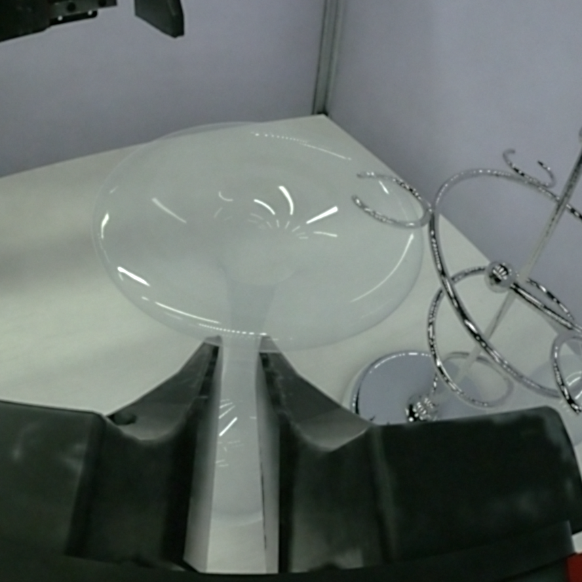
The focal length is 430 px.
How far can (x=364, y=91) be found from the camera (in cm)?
74.8

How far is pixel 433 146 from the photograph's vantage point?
64.7cm

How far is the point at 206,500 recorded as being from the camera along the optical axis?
0.097 metres

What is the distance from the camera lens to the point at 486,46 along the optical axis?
0.483 m

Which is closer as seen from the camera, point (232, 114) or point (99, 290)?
point (99, 290)

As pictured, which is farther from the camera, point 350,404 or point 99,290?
point 99,290

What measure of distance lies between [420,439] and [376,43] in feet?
2.599

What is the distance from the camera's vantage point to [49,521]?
2.5cm

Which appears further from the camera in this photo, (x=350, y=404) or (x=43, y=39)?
(x=43, y=39)

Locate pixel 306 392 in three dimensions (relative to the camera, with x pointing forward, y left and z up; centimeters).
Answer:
(9.3, -0.4, -2.2)

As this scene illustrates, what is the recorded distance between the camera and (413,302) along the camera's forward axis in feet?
1.650

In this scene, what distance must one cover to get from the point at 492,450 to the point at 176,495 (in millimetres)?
53

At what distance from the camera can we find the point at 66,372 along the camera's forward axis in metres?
0.382

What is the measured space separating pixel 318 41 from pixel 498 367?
78.8 cm

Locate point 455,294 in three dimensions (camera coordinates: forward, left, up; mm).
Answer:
(196, -79, -2)

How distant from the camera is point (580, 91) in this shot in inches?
15.35
